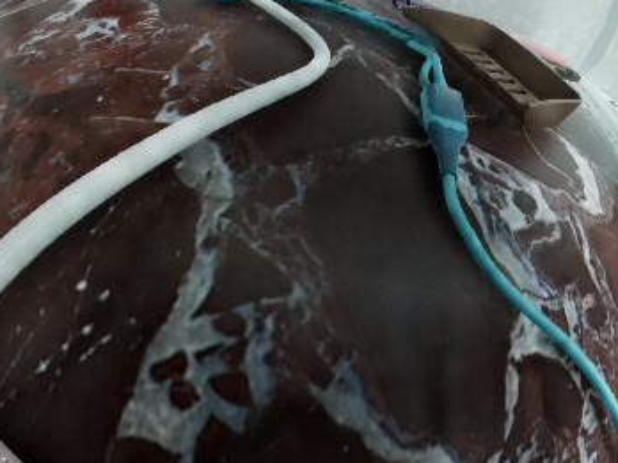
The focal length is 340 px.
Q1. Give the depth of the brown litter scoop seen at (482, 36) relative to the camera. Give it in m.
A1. Approximately 0.186m

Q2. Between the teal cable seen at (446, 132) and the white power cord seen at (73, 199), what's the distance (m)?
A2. Approximately 0.099m

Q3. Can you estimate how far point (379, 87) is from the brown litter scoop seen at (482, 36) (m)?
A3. Approximately 0.136m

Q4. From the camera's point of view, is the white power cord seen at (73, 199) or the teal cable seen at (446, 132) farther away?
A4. The teal cable

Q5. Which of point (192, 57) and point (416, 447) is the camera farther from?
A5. Point (192, 57)

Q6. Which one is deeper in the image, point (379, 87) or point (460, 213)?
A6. Point (379, 87)

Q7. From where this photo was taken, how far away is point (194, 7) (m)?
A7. Approximately 0.137m

